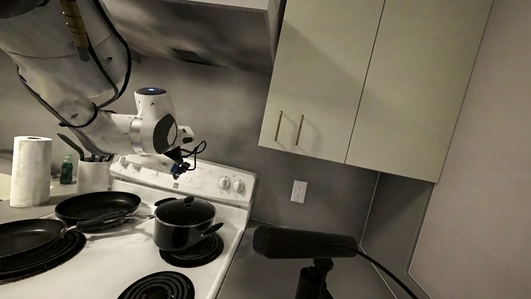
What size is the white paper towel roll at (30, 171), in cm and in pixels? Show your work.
True span ≈ 29.4 cm
Edges: (29, 206), (32, 136)
Apparent span = sqrt((32 - 29)^2 + (206 - 136)^2) = 70 px
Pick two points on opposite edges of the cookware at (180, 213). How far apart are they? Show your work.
True span ≈ 22.4 cm
Edges: (156, 219), (214, 206)
Apparent span = sqrt((214 - 156)^2 + (219 - 206)^2) = 59 px
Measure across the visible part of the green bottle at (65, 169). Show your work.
True span ≈ 16.9 cm
Edges: (65, 184), (66, 154)
Apparent span = sqrt((66 - 65)^2 + (184 - 154)^2) = 30 px
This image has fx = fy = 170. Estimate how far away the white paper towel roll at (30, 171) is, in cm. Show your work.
Depth = focal length * true span / apparent span = 170 * 29.4 / 70 = 71.4 cm
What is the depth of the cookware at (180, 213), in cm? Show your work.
Depth = focal length * true span / apparent span = 170 * 22.4 / 59 = 64.5 cm
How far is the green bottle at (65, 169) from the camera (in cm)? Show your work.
Depth = focal length * true span / apparent span = 170 * 16.9 / 30 = 95.8 cm
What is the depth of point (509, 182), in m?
0.397
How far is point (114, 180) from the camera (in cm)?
93.4
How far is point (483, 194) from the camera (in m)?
0.440
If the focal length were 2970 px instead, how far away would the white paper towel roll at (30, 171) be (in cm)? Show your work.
Depth = focal length * true span / apparent span = 2970 * 29.4 / 70 = 1247.4 cm
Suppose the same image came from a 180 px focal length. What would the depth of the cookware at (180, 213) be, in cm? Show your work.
Depth = focal length * true span / apparent span = 180 * 22.4 / 59 = 68.3 cm
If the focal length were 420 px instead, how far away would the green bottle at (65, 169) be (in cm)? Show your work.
Depth = focal length * true span / apparent span = 420 * 16.9 / 30 = 236.6 cm
